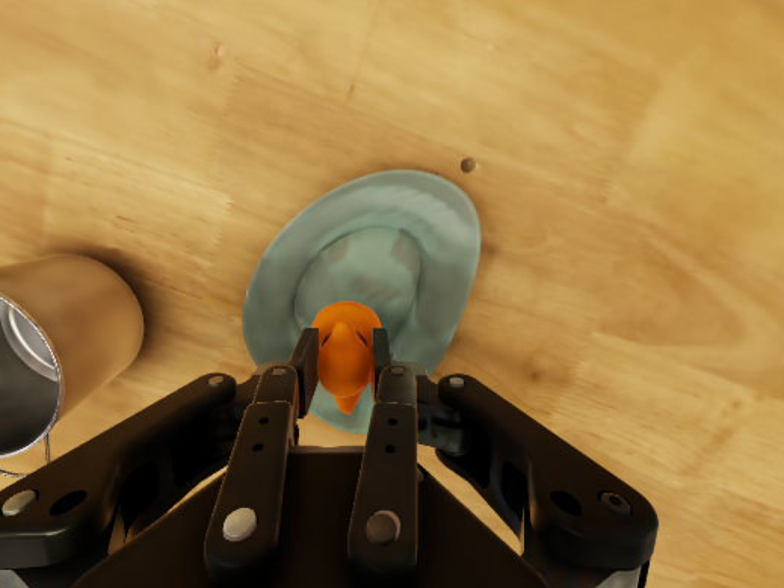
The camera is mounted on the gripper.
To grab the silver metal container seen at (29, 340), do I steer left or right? Easy: left.
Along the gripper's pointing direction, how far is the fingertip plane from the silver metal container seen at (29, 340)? 69 mm or so.
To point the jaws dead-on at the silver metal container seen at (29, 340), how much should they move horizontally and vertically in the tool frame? It's 218 mm to the left and 29 mm down in the gripper's frame.
